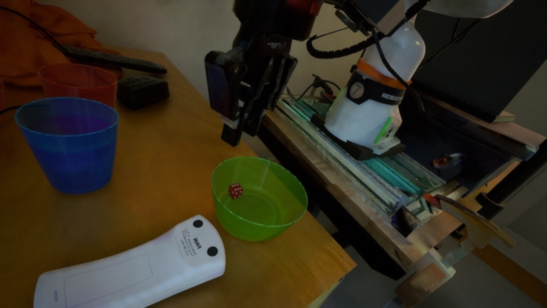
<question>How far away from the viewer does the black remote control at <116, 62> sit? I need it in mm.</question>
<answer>485</answer>
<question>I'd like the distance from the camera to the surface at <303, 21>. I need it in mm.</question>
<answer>192</answer>
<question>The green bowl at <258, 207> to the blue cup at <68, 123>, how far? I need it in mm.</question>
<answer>241</answer>
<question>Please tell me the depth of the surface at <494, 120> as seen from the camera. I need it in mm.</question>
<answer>588</answer>
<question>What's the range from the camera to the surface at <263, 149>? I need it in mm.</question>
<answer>1454</answer>
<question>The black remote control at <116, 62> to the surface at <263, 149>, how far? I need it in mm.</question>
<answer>1018</answer>
